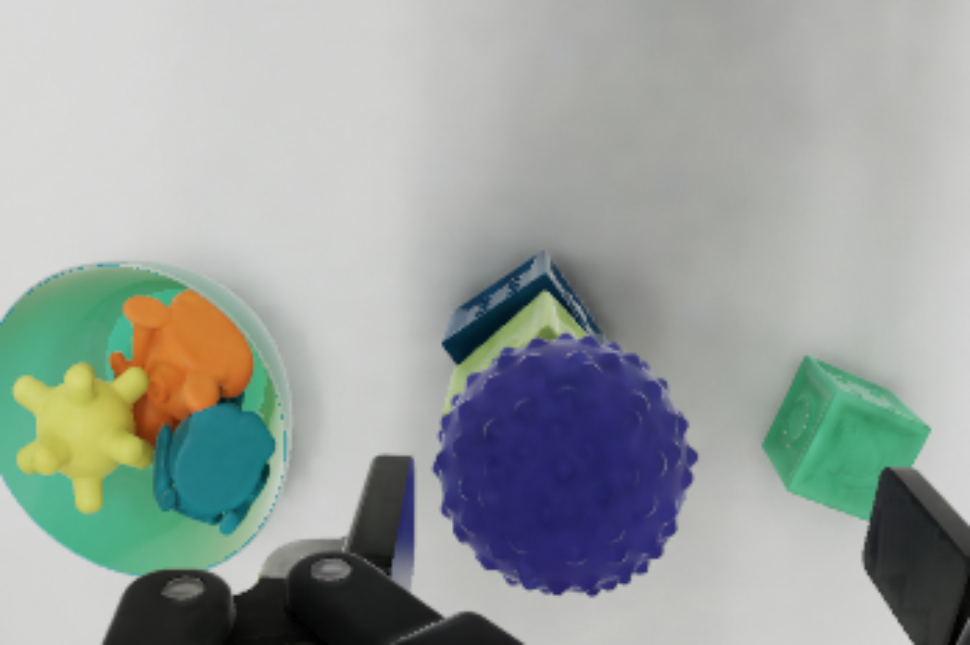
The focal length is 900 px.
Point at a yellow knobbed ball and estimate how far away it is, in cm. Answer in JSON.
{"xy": [101, 412], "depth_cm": 38.2}
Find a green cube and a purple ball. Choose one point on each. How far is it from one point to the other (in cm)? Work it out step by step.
Green cube: at (851, 418), depth: about 38.4 cm
Purple ball: at (590, 465), depth: about 25.4 cm
Difference in the image plane: about 14.1 cm
Depth difference = 38.4 - 25.4 = 13.0 cm
Total distance = sqrt(difference in the image plane^2 + depth difference^2) = sqrt(14.1^2 + 13.0^2) = 19.2 cm
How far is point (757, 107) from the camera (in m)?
0.38
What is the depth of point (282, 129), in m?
0.40
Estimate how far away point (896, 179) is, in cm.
38.9
